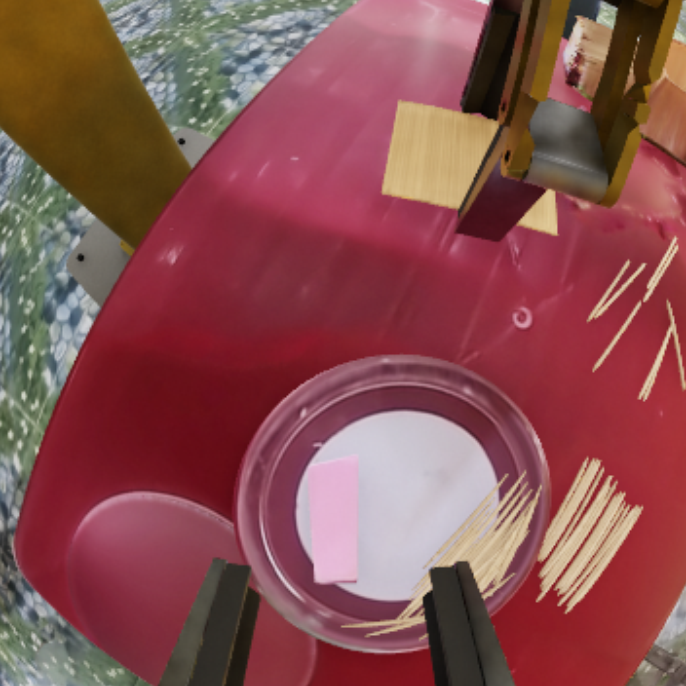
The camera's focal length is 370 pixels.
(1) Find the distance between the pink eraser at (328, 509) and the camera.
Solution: roughly 14.9 cm
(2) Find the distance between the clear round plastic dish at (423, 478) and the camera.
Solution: roughly 16.0 cm
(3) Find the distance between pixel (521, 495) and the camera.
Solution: roughly 15.7 cm
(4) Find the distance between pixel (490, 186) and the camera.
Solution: roughly 11.2 cm
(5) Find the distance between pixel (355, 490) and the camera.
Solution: roughly 15.0 cm
